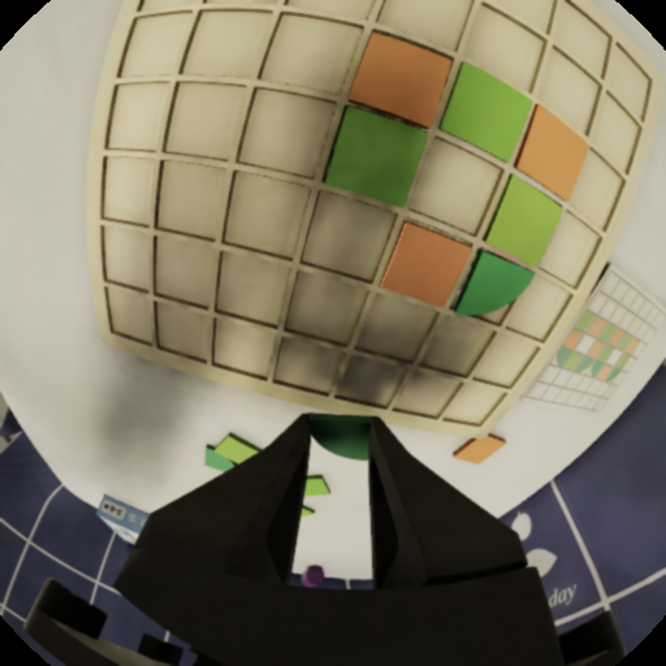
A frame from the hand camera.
Operator: Looking at the gripper, is the green square tile at (539,219) off to its left or its right?
Robot: right
Operator: Looking at the gripper, is the wooden grid board at (180,226) off to its left or its right?
Robot: left
Operator: Looking at the gripper, is the green square at (381,148) off to its left or its right?
Robot: right
Operator: Looking at the gripper, is the orange square at (431,260) off to its left or its right?
Robot: right
Operator: From the hand camera, give the green square tile at (539,219)'s vertical offset from the gripper centerline.
Robot: 3 inches up
Operator: Find the depth of the orange square at (431,260).
Robot: 4 inches
Operator: To center the gripper's aim on the green square at (381,148), which vertical direction in the camera picture?
Robot: up
